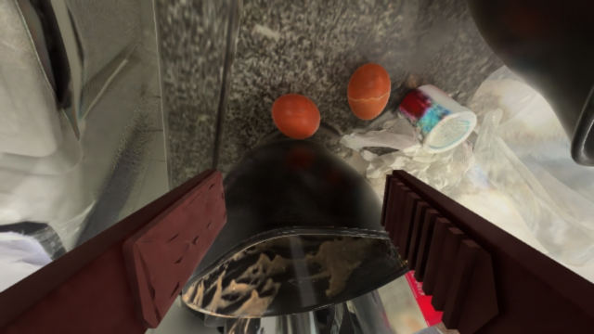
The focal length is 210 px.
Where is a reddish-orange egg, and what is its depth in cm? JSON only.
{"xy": [285, 110], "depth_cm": 20.8}
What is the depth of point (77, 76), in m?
0.505
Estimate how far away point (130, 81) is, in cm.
83.5
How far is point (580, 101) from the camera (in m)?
0.093
